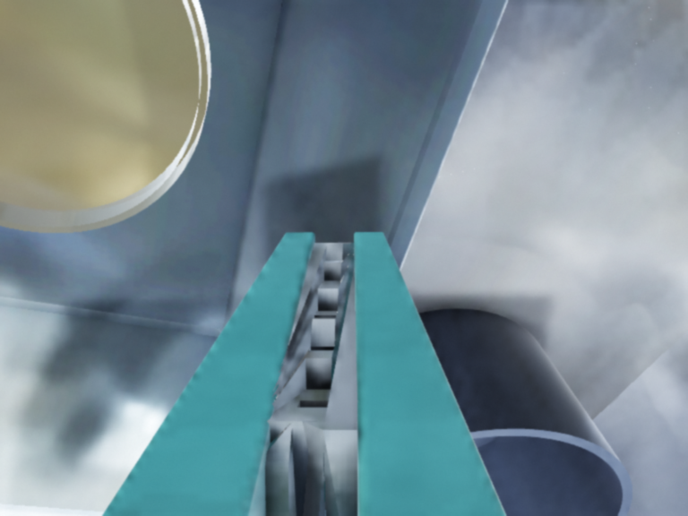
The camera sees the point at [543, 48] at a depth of 14.1 cm.
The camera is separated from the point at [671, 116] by 15.5 cm.
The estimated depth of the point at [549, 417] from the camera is 14.9 cm.
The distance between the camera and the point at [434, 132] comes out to 9.3 cm.
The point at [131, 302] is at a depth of 17.8 cm.
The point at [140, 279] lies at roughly 17.2 cm from the camera.
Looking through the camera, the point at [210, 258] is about 16.9 cm away.
